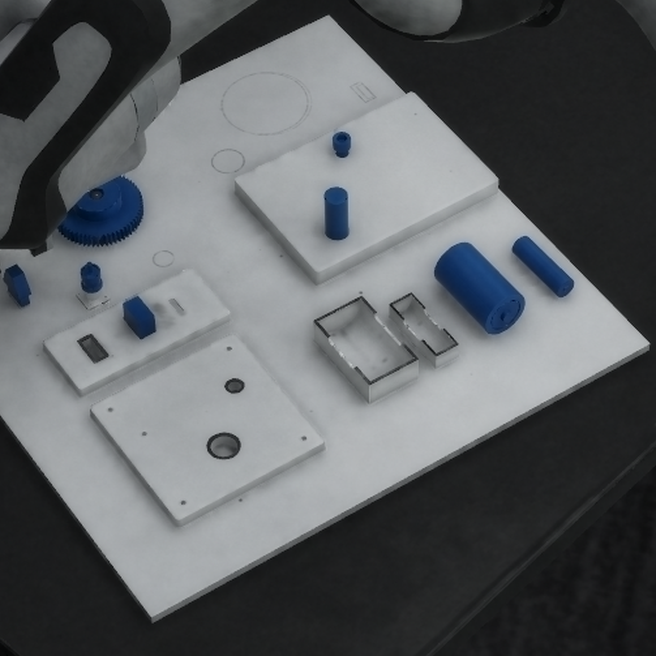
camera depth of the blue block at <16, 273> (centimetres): 175
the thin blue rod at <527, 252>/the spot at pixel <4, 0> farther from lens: thin blue rod at <527, 252>
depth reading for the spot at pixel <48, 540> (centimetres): 165
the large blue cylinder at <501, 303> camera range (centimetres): 171
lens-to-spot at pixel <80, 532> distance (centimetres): 165
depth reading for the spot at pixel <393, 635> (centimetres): 160
